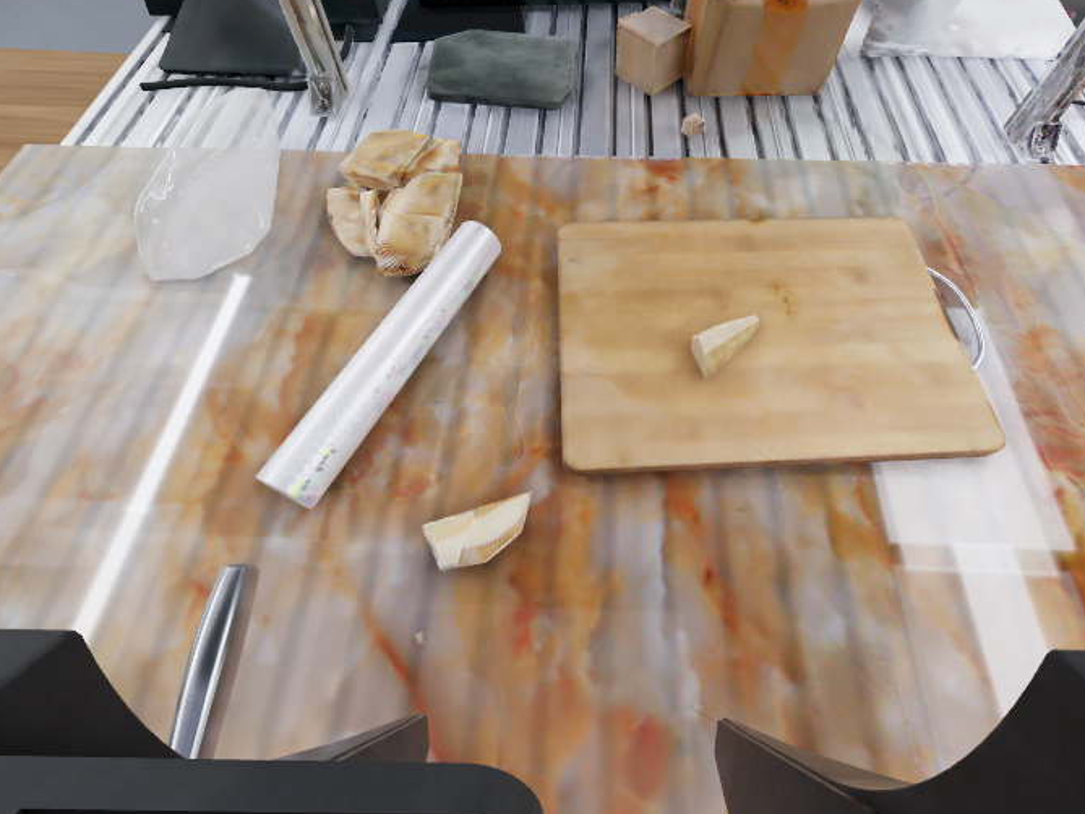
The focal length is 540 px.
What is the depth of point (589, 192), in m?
0.55
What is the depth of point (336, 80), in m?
0.59
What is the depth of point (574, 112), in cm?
63.1
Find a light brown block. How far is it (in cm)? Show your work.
Location: (647, 44)
Endpoints: (618, 44), (685, 57)
Apparent size = sqrt((685 - 618)^2 + (57 - 44)^2) = 68 px
Actual size: about 8.0 cm
Depth = focal length * actual size / apparent size = 540 * 8.0 / 68 = 63.5 cm
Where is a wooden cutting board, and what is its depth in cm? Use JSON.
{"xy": [839, 398], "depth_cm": 41.9}
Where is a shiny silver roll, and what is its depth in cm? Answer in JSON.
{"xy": [333, 435], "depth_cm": 36.9}
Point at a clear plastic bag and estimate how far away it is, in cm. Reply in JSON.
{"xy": [185, 218], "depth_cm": 46.0}
